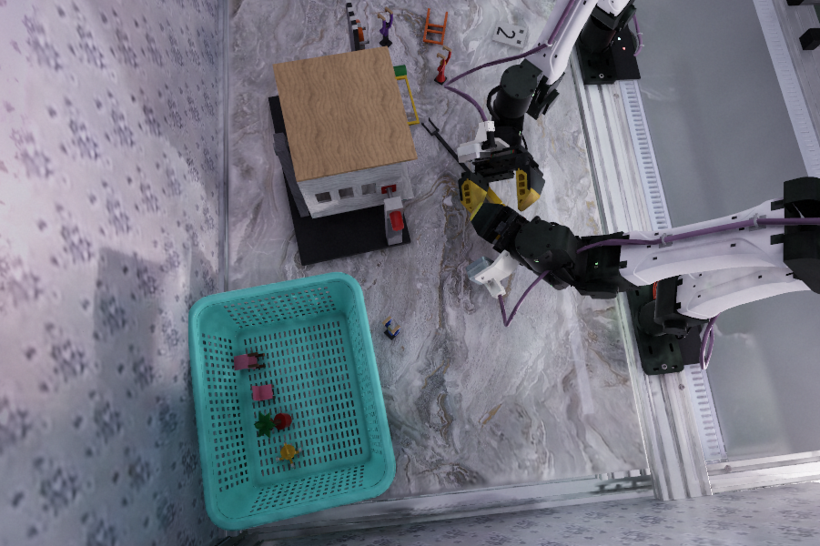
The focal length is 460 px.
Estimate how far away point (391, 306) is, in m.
0.830
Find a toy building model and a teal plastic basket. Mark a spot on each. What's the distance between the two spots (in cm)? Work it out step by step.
Toy building model: pixel (354, 133), depth: about 67.3 cm
Teal plastic basket: pixel (376, 465), depth: about 71.9 cm
Difference across the image: about 50.6 cm
Depth difference = 71.9 - 67.3 = 4.6 cm
Straight-line distance = sqrt(difference across the image^2 + depth difference^2) = sqrt(50.6^2 + 4.6^2) = 50.8 cm
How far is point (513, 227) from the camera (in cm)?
71.7
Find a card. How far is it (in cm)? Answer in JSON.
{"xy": [501, 35], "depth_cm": 97.4}
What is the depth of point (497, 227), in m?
0.722
